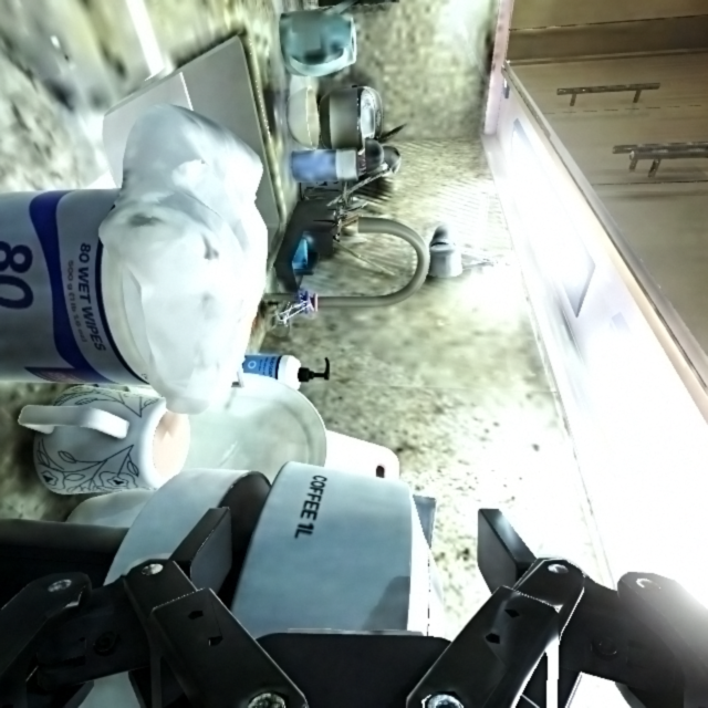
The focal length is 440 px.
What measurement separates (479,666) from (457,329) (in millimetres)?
869

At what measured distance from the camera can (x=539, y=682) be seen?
84mm

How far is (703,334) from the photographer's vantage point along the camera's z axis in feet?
1.418

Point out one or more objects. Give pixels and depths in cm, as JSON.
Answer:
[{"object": "patterned mug", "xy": [66, 455], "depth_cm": 36.3}, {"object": "teal container", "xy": [323, 42], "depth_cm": 100.3}]

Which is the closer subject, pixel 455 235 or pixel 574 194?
pixel 574 194

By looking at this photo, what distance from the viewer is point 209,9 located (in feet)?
2.187

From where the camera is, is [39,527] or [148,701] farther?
[39,527]

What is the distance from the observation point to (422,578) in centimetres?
17.1

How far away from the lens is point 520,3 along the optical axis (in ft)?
3.986

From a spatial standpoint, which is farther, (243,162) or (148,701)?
(243,162)

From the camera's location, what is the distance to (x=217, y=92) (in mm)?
890

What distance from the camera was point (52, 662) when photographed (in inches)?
3.77

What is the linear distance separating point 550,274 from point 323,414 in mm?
625

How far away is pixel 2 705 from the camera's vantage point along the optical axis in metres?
0.075

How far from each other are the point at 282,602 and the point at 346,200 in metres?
1.196

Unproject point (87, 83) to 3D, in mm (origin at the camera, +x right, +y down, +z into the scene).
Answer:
(-257, -261, 421)

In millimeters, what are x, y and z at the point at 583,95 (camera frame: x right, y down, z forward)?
(539, -606, 1025)

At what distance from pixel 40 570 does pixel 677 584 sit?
251 millimetres
